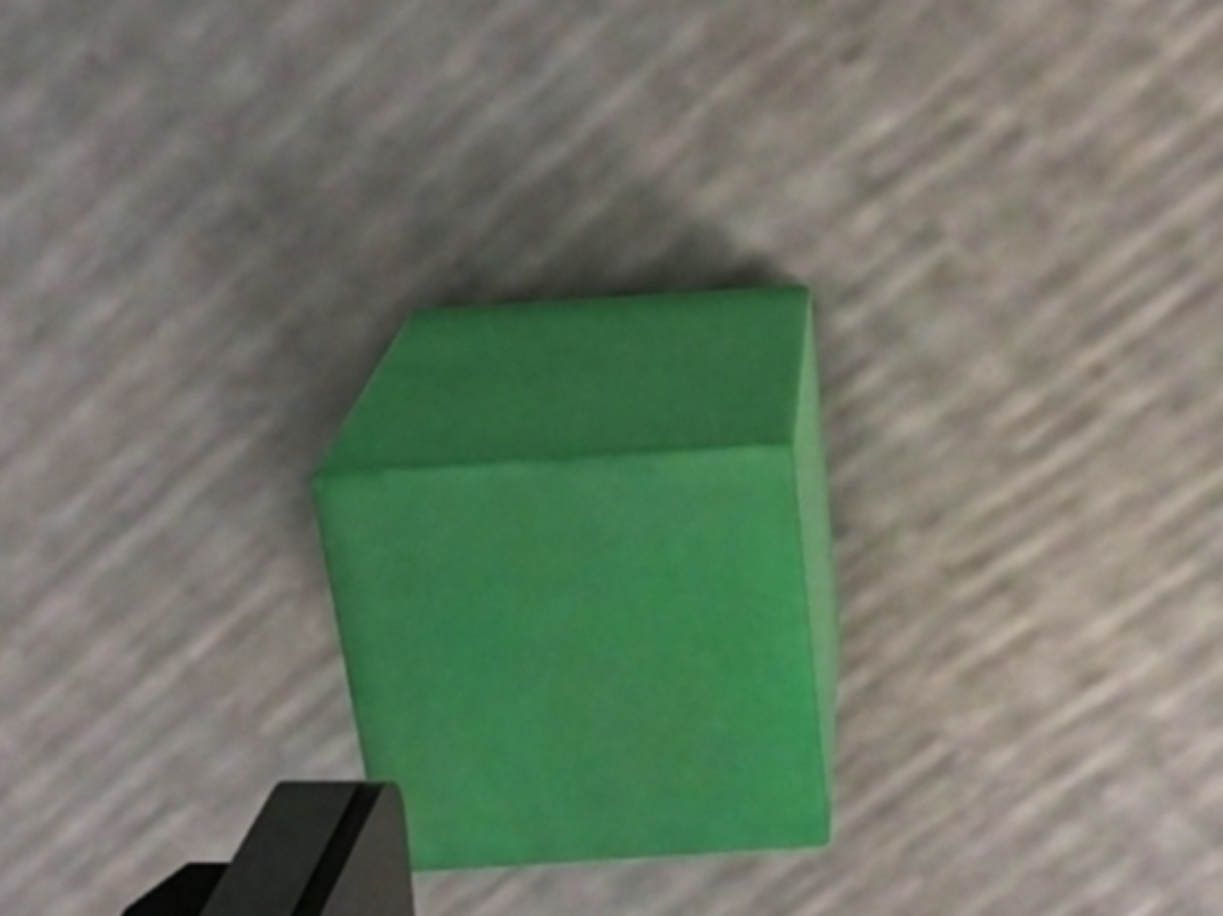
**How wide is the green cube from the gripper's point of view?
a: 5.7 centimeters b: 9.7 centimeters**
a

**How far is the green cube from me, looking through this camera?
a: 40.1 centimeters b: 23.2 centimeters**
b

